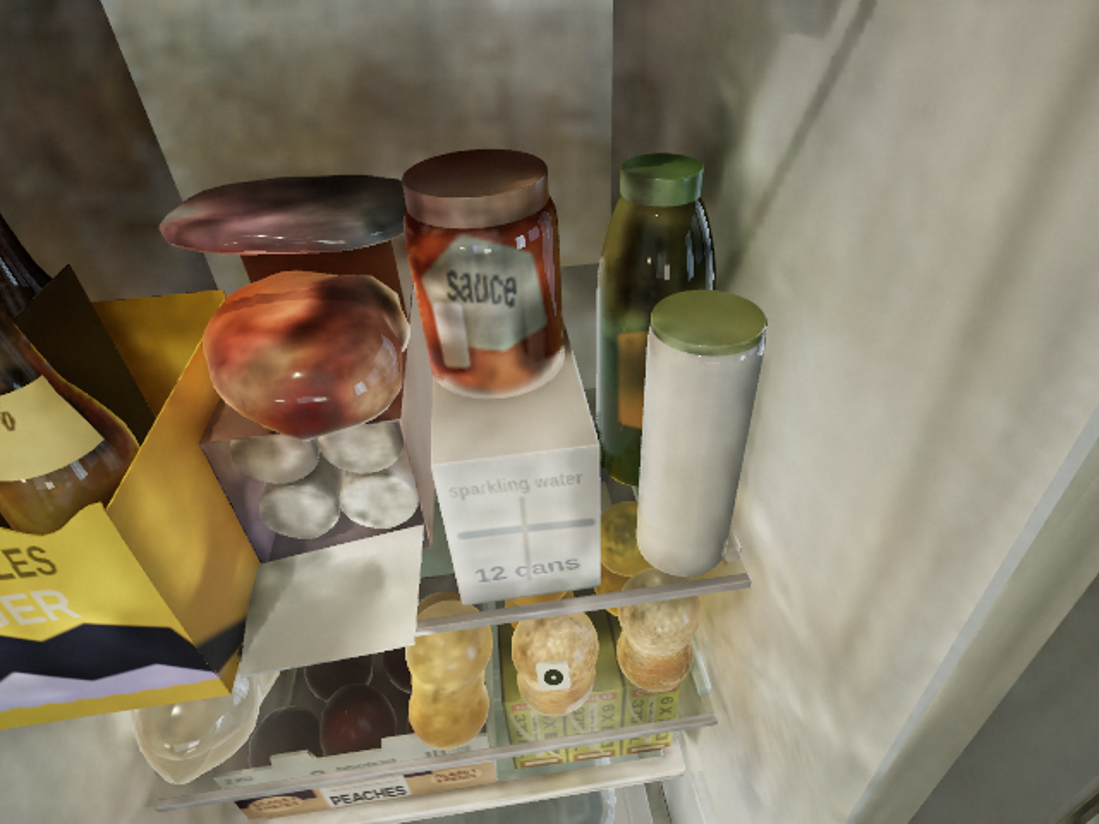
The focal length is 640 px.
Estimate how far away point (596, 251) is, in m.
0.722
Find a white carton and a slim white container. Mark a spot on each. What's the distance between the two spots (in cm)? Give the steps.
White carton: pixel (505, 454), depth ~ 31.2 cm
Slim white container: pixel (698, 340), depth ~ 28.8 cm
Difference across the image ~ 10.2 cm
Depth difference = 31.2 - 28.8 = 2.4 cm
Total distance = sqrt(difference across the image**2 + depth difference**2) = sqrt(10.2**2 + 2.4**2) = 10.5 cm
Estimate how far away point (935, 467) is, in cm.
21.5
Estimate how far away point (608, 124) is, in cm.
64.0
